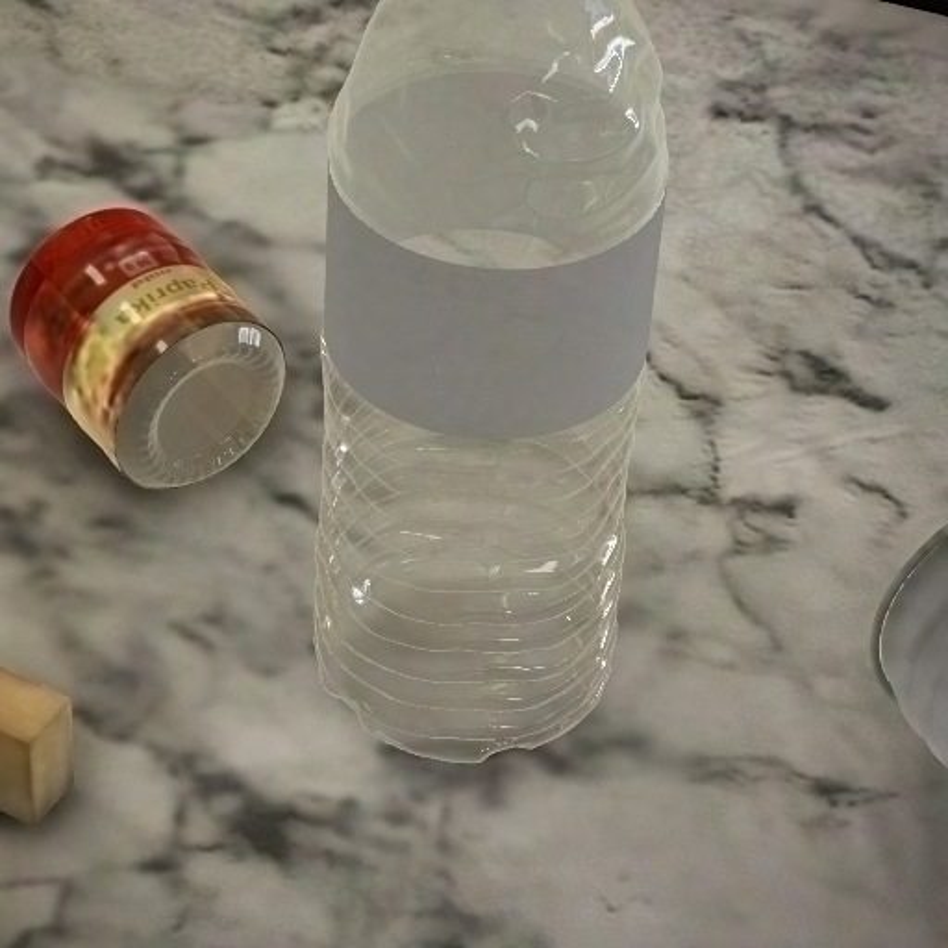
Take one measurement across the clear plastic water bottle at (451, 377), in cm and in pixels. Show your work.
Real size: about 6.1 cm
Opposite edges: (322, 373), (642, 385)
Apparent size = sqrt((642 - 322)^2 + (385 - 373)^2) = 320 px
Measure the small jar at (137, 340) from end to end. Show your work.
Real size: about 5.9 cm
Opposite edges: (60, 261), (245, 451)
Apparent size = sqrt((245 - 60)^2 + (451 - 261)^2) = 265 px
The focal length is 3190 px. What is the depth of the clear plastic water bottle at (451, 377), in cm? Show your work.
Distance = focal length * real size / apparent size = 3190 * 6.1 / 320 = 60.8 cm
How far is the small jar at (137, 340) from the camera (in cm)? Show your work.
Distance = focal length * real size / apparent size = 3190 * 5.9 / 265 = 71.0 cm
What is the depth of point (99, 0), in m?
0.860
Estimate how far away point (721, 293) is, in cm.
78.3
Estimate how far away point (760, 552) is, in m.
0.716
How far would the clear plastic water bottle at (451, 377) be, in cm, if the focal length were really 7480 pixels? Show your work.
Distance = focal length * real size / apparent size = 7480 * 6.1 / 320 = 142.6 cm
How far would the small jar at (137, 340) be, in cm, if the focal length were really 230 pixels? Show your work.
Distance = focal length * real size / apparent size = 230 * 5.9 / 265 = 5.1 cm
